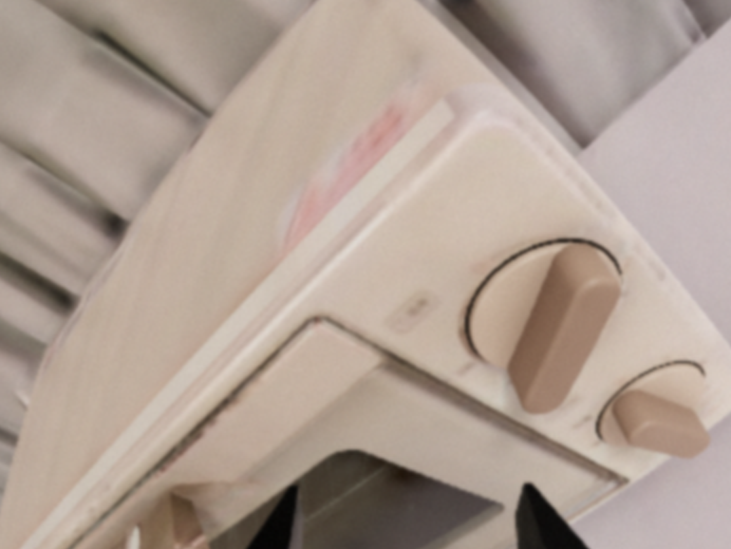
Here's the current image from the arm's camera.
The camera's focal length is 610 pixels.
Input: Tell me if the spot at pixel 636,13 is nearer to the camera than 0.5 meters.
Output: Yes
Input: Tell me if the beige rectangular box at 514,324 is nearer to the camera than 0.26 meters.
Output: Yes
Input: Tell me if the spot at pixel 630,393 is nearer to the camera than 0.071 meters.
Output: No
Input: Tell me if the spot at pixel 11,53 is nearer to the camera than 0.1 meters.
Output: No
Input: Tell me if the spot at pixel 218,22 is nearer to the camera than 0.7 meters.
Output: Yes
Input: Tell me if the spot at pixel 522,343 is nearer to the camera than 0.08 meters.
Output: No
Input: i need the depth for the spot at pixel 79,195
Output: 0.388 meters, roughly.
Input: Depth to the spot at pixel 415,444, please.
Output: Roughly 0.179 meters.
